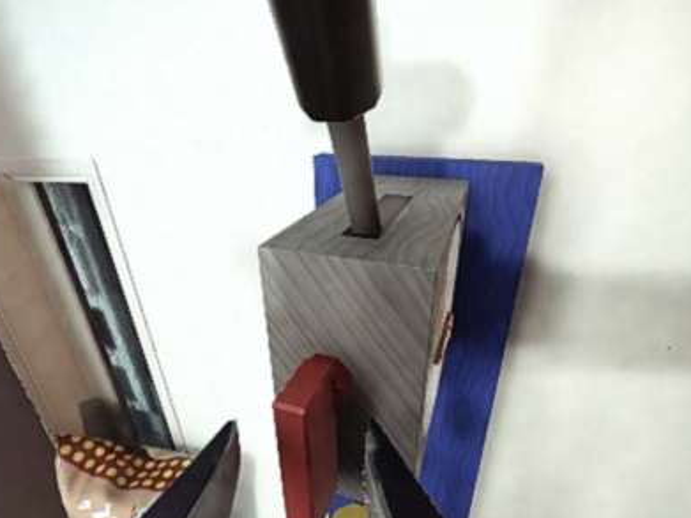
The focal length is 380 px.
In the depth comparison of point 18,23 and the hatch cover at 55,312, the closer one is point 18,23.
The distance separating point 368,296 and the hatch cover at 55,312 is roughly 38.7 centimeters.
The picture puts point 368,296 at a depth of 10.2 centimeters.
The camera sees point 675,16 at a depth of 15.3 centimeters.
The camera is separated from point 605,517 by 24.6 centimeters.
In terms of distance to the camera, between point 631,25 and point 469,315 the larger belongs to point 469,315.
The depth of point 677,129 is 16.4 centimeters.
